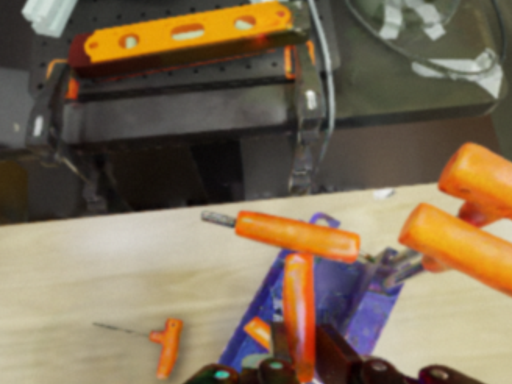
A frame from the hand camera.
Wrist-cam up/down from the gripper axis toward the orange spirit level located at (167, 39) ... up
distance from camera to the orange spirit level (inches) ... 13.2
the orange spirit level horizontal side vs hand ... left
